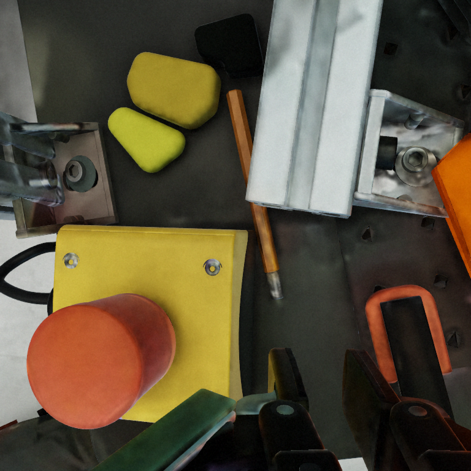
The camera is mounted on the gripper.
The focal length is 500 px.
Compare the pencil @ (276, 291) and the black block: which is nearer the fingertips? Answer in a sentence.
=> The pencil is nearest.
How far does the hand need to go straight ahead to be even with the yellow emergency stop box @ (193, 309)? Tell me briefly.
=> About 0.024 meters along the axis.
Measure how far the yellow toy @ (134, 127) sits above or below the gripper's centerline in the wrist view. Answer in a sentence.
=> Move 0.083 meters up.
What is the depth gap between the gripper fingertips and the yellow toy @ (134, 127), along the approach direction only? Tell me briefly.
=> 0.091 meters more.
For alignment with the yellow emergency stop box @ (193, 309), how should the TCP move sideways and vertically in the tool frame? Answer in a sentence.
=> Move 0.042 meters left and 0.015 meters up.
